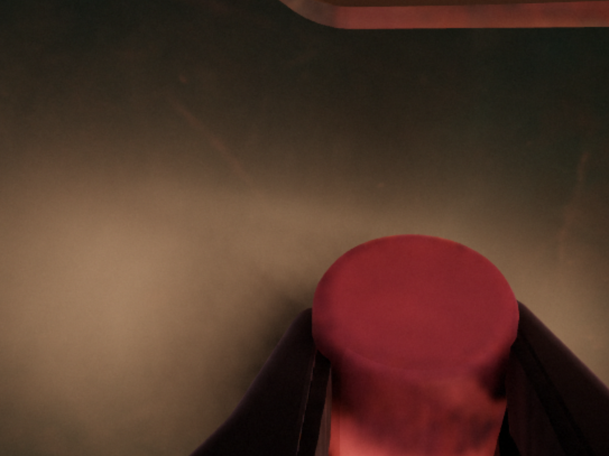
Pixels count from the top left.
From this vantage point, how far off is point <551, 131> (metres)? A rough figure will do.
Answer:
0.21 metres.
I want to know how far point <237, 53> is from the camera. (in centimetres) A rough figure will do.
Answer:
19 centimetres.
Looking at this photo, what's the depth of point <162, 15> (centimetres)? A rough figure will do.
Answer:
19 centimetres.
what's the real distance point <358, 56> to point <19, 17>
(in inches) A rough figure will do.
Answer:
3 inches.
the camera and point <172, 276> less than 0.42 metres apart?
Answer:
Yes.
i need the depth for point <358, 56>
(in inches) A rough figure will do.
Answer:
8 inches.
